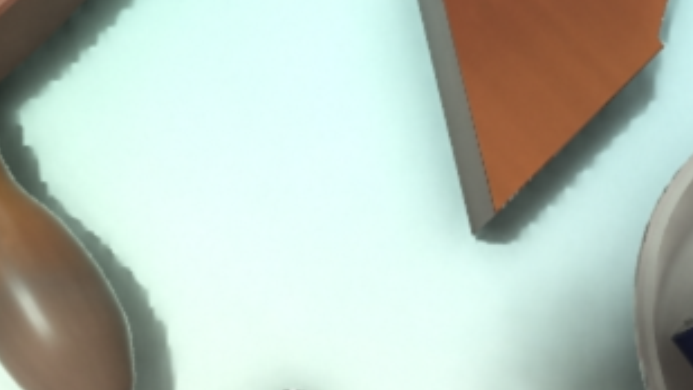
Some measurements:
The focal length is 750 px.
point x=45, y=247 depth (from camera): 0.16 meters
point x=664, y=341 depth value: 0.19 meters
camera-to-point x=93, y=294 distance: 0.16 meters
Euclidean distance point x=566, y=128 to point x=93, y=294: 0.11 meters
